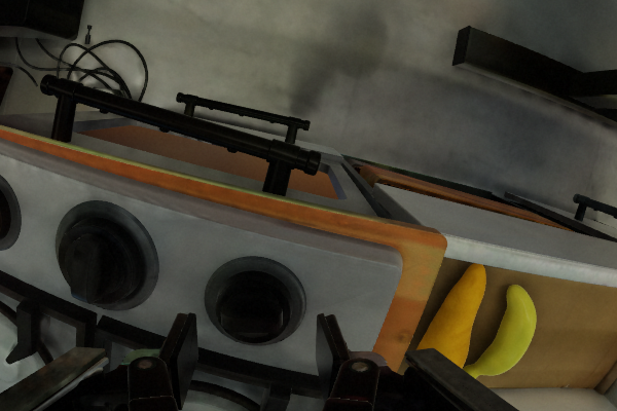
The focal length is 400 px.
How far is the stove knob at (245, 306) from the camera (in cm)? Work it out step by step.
True span ~ 3.6 cm
Endpoints: (215, 306), (293, 306)
Span in the image = 293 - 215 = 78 px
Depth = focal length * true span / span in the image = 400 * 3.6 / 78 = 18.5 cm
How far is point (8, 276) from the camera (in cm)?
19.6
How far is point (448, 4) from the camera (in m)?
0.712
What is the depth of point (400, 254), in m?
0.193
